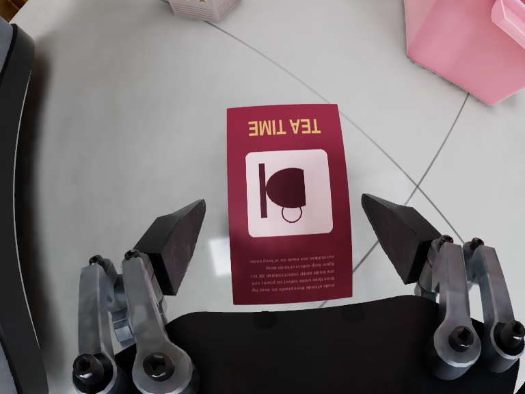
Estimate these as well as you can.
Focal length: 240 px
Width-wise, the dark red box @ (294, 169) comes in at 61 millimeters.
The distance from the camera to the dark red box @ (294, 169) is 120 millimeters.
